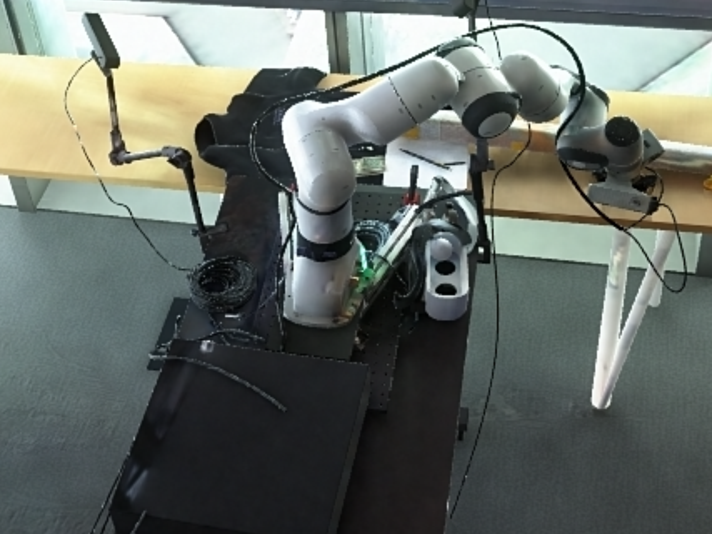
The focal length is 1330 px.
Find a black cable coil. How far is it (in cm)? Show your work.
Position in the image: (219, 302)
Endpoints: (186, 285), (256, 285)
Size in the image = 256 - 186 = 70 px
Real size ~ 15.1 cm
Distance from the camera = focal length * real size / size in the image = 1330 * 15.1 / 70 = 286.9 cm
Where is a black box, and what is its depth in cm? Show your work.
Position in the image: (242, 479)
Endpoints: (137, 430), (351, 468)
Size in the image = sqrt((351 - 137)**2 + (468 - 430)**2) = 217 px
Real size ~ 40.9 cm
Distance from the camera = focal length * real size / size in the image = 1330 * 40.9 / 217 = 250.7 cm
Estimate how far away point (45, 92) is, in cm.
361.4
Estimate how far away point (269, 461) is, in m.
2.428
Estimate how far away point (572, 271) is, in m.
3.876
